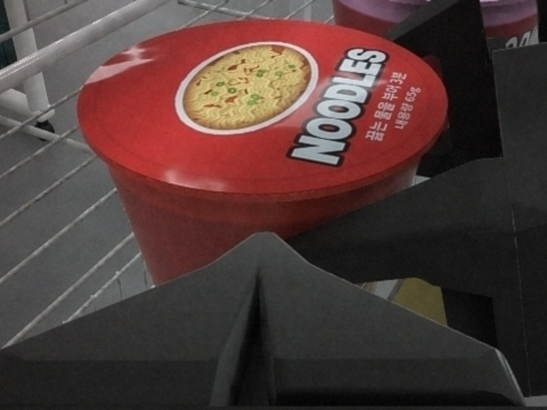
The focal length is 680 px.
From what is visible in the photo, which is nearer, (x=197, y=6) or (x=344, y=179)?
(x=344, y=179)

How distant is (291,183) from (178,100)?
0.146 ft

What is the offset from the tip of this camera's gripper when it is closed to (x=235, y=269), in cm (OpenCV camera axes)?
(-0.3, -0.2, -4.0)

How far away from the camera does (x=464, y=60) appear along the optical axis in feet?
0.685

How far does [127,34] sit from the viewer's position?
6.187 feet

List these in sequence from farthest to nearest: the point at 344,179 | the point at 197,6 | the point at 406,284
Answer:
1. the point at 406,284
2. the point at 197,6
3. the point at 344,179

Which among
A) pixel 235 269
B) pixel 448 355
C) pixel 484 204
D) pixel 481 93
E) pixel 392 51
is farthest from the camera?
pixel 481 93

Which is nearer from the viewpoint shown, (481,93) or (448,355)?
(448,355)

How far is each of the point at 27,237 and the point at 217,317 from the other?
118.9cm

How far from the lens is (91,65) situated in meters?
1.729

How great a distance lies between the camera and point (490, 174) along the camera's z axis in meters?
0.124

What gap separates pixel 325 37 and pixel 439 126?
5.7 centimetres

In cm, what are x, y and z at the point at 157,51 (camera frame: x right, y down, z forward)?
(-3.3, -4.4, 19.5)

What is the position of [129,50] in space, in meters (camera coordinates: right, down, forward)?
(-0.041, -0.044, 0.197)

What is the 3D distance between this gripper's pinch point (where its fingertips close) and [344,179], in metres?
0.026

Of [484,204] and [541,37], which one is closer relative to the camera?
[484,204]

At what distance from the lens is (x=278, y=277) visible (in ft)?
0.279

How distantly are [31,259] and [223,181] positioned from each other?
0.124 meters

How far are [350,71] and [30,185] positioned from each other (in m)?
1.223

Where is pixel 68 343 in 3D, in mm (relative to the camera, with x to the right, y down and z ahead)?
(-17, 12, 58)

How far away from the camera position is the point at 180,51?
0.194 metres

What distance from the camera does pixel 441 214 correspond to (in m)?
0.123

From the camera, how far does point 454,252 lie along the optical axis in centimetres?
12.1

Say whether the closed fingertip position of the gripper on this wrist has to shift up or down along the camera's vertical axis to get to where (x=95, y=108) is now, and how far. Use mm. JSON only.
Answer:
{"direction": "up", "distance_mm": 35}

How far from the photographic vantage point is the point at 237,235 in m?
0.153

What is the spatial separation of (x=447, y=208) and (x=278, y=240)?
0.032 metres

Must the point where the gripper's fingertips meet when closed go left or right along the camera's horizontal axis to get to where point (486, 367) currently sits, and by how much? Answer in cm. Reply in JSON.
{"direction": "right", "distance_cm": 1.8}
